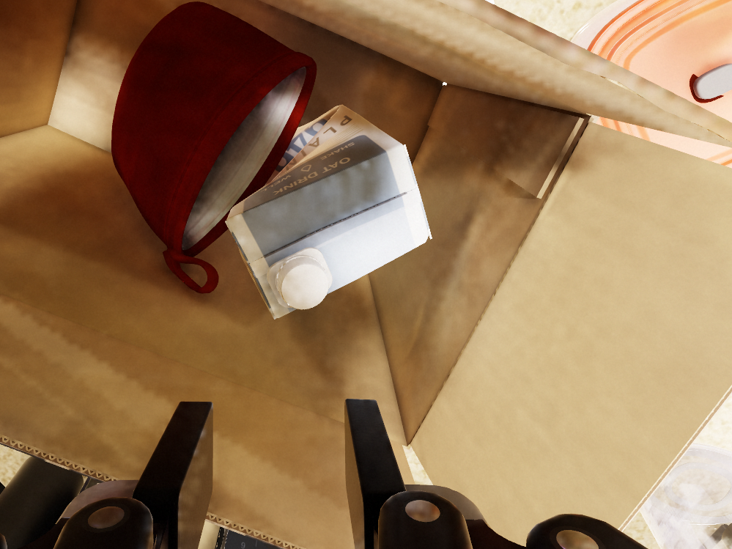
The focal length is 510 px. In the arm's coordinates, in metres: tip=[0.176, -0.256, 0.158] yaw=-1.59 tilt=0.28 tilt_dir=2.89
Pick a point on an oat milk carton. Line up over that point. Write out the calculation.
Oat milk carton: pixel (363, 218)
Where the gripper would land: (307, 222)
Error right in the image ≈ 0.027 m
Error up in the image ≈ 0.002 m
Image right, in the arm's axes = (cos(yaw), sin(yaw)) = (cos(-1.59), sin(-1.59)) = (-0.019, -1.000)
Image up, in the arm's axes = (-sin(yaw), cos(yaw)) = (1.000, -0.019)
Move = error right · image right + error up · image up = 0.027 · (-0.019, -1.000) + 0.002 · (1.000, -0.019) = (0.001, -0.027) m
Goal = tip + move = (0.176, -0.256) + (0.001, -0.027) = (0.177, -0.283) m
Length of the move = √(0.001² + (-0.027)²) = 0.027 m
Already lined up (within 0.02 m)? 0.027 ≥ 0.02, so no
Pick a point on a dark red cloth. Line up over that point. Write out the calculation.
Dark red cloth: pixel (224, 96)
Where the gripper would land: (307, 222)
Error right in the image ≈ -0.050 m
Error up in the image ≈ 0.055 m
Image right, in the arm's axes = (cos(yaw), sin(yaw)) = (cos(-1.59), sin(-1.59)) = (-0.019, -1.000)
Image up, in the arm's axes = (-sin(yaw), cos(yaw)) = (1.000, -0.019)
Move = error right · image right + error up · image up = -0.050 · (-0.019, -1.000) + 0.055 · (1.000, -0.019) = (0.056, 0.049) m
Goal = tip + move = (0.176, -0.256) + (0.056, 0.049) = (0.232, -0.207) m
Length of the move = √(0.056² + 0.049²) = 0.074 m
Already lined up (within 0.02 m)? 0.074 ≥ 0.02, so no
